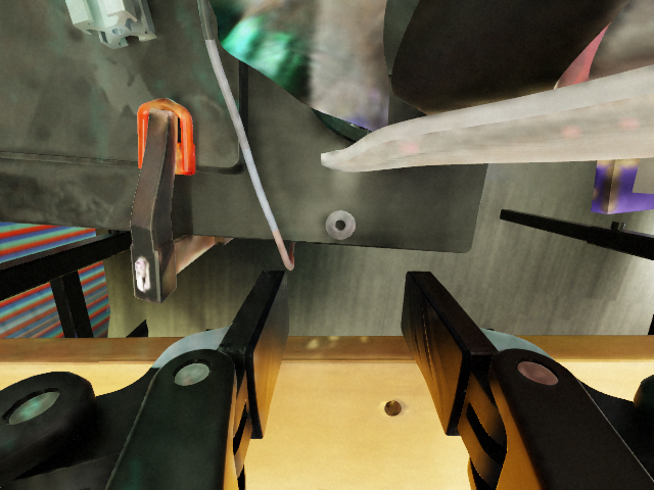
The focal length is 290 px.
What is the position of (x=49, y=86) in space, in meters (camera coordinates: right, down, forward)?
(-0.153, -0.088, 0.160)

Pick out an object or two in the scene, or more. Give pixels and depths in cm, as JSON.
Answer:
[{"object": "washer", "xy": [339, 235], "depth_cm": 19.1}]

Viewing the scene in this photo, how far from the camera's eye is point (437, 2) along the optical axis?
0.050m

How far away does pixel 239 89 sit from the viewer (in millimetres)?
161

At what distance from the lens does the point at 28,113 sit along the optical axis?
16.3cm

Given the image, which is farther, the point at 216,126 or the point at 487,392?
the point at 216,126

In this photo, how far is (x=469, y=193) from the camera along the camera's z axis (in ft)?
0.612

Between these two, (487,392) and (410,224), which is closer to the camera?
(487,392)

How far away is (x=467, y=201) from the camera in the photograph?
188 millimetres

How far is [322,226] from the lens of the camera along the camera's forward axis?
192 millimetres

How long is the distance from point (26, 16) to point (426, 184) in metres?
0.237

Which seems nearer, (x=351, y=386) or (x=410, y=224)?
(x=351, y=386)

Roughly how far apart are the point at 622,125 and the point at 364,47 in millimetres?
48

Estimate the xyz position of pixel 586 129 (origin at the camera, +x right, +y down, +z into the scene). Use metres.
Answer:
(0.040, -0.018, 0.045)

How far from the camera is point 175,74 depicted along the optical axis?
158mm

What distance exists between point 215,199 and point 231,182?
0.016 metres

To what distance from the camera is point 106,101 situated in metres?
0.162

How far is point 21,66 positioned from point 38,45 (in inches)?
0.60
